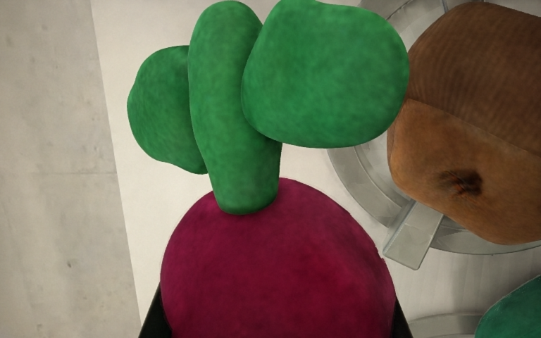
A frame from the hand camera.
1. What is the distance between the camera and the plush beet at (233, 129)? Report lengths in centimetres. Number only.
11
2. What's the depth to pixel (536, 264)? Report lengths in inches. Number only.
10
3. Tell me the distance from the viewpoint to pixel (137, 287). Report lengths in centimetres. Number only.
32
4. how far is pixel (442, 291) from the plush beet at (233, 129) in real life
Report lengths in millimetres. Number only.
195
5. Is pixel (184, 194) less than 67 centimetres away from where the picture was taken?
Yep.
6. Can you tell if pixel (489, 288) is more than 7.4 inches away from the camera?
Yep.
